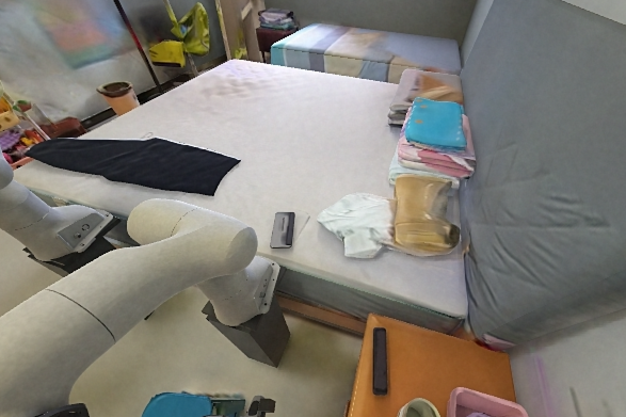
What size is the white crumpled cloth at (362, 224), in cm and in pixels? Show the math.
True span ≈ 28.6 cm
Opposite edges: (318, 222), (394, 227)
Span in the image = √((394 − 318)² + (227 − 222)²) = 76 px
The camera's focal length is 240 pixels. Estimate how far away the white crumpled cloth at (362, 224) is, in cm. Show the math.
Distance = focal length × true span / span in the image = 240 × 28.6 / 76 = 90.3 cm
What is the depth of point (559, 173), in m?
0.538
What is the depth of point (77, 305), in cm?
29.1
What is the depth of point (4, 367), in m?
0.241
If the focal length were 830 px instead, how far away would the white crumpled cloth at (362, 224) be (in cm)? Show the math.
Distance = focal length × true span / span in the image = 830 × 28.6 / 76 = 312.3 cm
